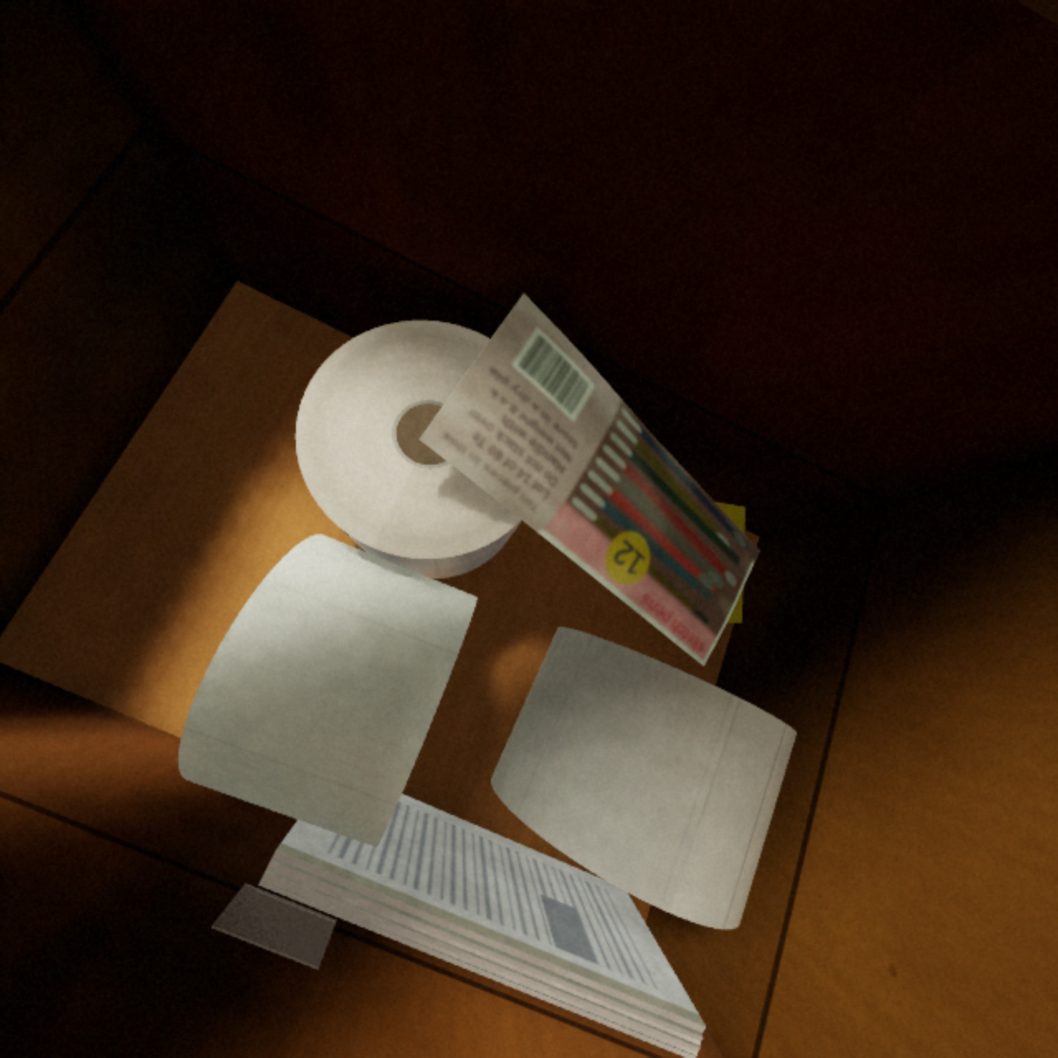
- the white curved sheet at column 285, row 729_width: 0.068 m
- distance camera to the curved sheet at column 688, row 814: 0.157 m
